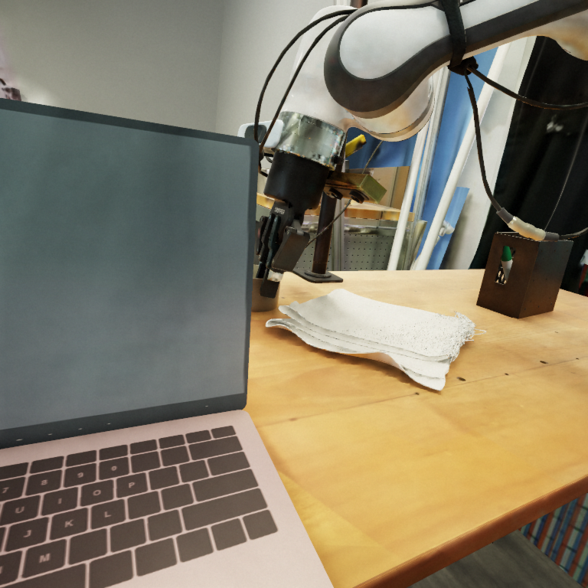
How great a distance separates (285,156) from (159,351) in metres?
0.320

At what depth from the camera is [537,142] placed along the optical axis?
123.0 centimetres

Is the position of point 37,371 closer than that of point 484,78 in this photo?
Yes

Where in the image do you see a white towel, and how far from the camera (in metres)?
(352,324), 0.576 metres

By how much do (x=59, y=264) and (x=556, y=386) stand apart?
0.513 meters

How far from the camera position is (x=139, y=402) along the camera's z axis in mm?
302

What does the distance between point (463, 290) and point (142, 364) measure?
0.751m

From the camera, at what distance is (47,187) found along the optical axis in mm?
258

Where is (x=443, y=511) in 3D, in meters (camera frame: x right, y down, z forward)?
(0.098, 0.142, 0.283)

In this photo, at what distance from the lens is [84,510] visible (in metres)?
0.232

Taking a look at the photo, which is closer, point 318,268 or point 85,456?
point 85,456

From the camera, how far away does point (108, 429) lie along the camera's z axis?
0.294 m

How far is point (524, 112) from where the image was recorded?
1254mm

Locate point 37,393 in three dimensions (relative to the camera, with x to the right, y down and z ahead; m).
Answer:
(-0.160, 0.062, 0.270)

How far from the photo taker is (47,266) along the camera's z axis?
26.4 centimetres

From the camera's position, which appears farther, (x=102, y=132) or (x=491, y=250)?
(x=491, y=250)

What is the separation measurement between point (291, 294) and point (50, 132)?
0.487 m

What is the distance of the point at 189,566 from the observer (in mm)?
211
